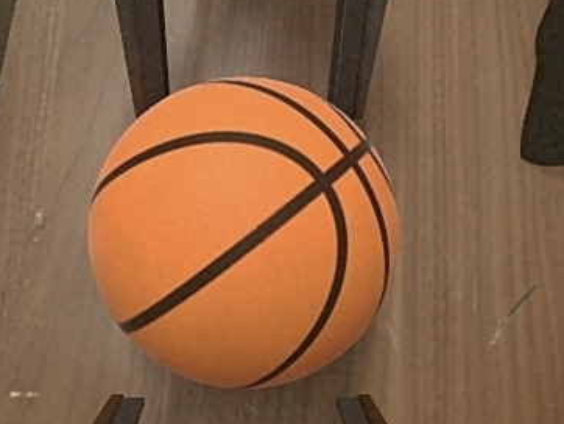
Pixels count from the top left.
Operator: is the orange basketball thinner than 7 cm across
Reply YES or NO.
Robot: NO
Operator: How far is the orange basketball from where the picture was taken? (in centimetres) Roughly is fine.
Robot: approximately 15 cm
